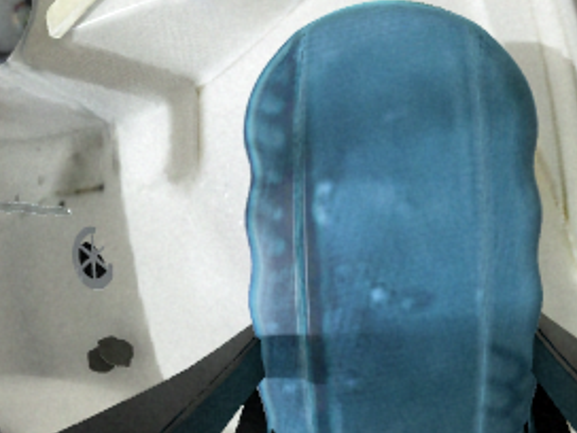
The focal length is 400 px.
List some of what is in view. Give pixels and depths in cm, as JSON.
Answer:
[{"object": "cream soap bar", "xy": [75, 3], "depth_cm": 16.1}, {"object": "chrome tap", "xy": [1, 30], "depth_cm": 17.3}]

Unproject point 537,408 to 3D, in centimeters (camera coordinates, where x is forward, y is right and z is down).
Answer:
(6.9, 5.2, 4.4)

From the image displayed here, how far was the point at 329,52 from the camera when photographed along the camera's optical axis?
0.251 feet

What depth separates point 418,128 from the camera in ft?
0.231

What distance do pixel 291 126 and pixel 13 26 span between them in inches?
8.11

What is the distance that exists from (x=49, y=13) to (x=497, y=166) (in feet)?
0.706

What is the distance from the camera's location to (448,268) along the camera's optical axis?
0.069 meters

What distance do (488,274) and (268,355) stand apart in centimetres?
4.8

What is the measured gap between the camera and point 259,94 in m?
0.083

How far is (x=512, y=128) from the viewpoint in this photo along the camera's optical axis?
0.223 feet

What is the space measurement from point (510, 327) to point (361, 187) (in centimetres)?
4.0

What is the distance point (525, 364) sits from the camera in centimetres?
6.7

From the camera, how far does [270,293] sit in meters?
0.081

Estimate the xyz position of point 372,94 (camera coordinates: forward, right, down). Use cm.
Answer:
(7.3, 1.6, -2.3)

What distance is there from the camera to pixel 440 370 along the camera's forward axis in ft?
0.229
